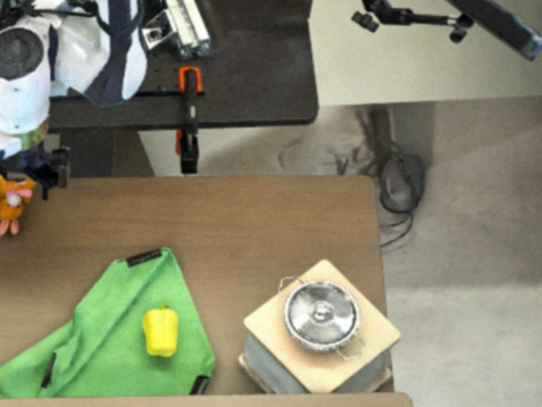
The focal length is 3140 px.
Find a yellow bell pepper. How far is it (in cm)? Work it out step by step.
Position in the image: (166, 318)
Endpoints: (144, 329), (177, 329)
Span in the image = 177 - 144 = 33 px
Physical span ≈ 4.4 cm
Depth = focal length × physical span / span in the image = 3140 × 4.4 / 33 = 418.7 cm
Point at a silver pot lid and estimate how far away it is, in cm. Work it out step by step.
Position in the image: (317, 324)
Endpoints: (283, 313), (360, 313)
Span in the image = 360 - 283 = 77 px
Physical span ≈ 9.9 cm
Depth = focal length × physical span / span in the image = 3140 × 9.9 / 77 = 403.7 cm
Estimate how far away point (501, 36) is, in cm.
410.5
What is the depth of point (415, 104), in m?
5.224
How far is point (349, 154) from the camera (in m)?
5.167
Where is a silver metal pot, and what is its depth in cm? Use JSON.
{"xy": [326, 353], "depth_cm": 403.0}
